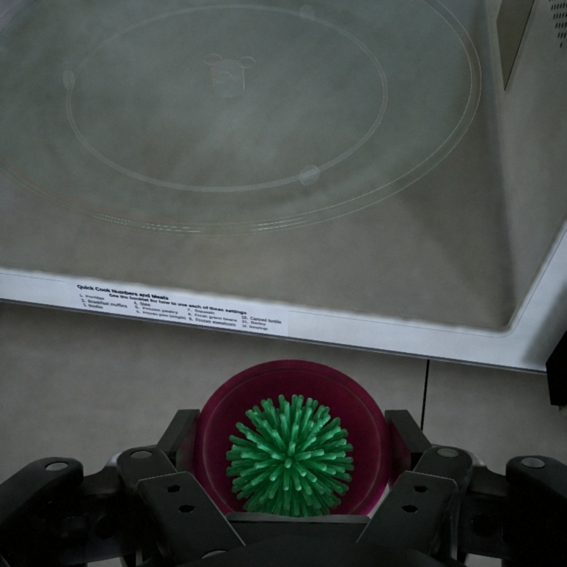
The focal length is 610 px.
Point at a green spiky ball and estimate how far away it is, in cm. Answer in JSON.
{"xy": [277, 463], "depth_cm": 18.1}
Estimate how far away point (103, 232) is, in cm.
37.5
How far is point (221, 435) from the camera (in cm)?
20.2
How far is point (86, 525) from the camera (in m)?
0.141
